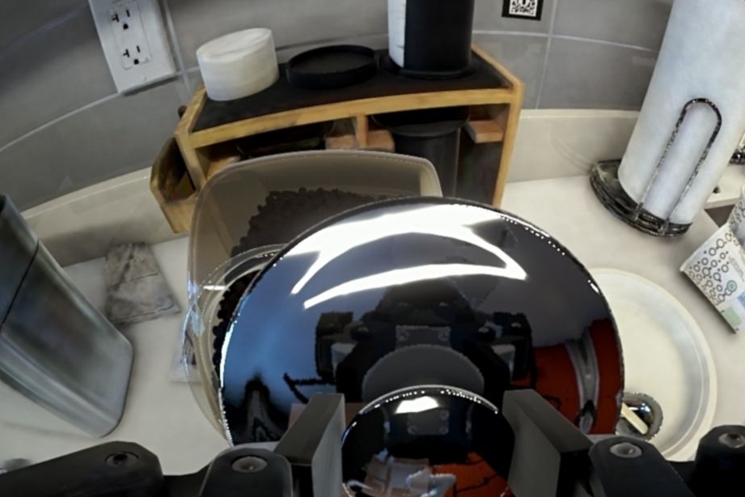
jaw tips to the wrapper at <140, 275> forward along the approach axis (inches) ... 11.6
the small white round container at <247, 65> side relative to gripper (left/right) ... left
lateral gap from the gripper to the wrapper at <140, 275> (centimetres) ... left 32.4
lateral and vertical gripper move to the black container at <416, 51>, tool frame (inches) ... right 0.2 / up 8.1
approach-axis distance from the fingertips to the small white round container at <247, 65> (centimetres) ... 14.8
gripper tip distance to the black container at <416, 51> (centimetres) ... 26.2
